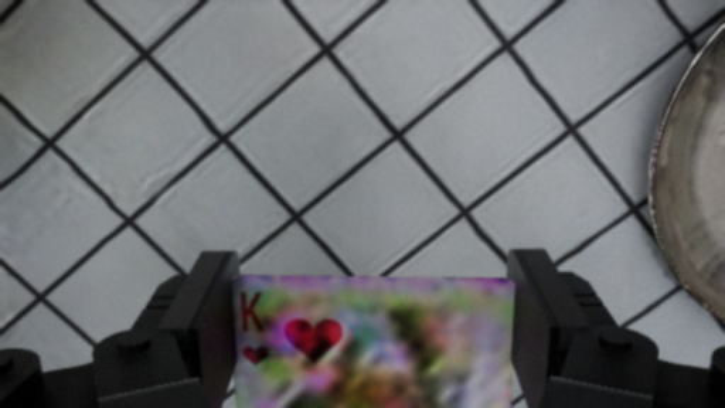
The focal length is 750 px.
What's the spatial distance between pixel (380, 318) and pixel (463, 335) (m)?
0.017 m
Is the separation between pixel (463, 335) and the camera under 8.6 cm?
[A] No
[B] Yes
[A]
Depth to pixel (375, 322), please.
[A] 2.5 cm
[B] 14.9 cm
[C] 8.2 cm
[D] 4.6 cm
[B]
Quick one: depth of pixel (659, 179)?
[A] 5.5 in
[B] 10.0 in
[B]
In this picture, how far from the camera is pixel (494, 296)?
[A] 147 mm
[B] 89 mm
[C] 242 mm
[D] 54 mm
[A]
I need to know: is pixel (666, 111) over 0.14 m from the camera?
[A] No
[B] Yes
[B]
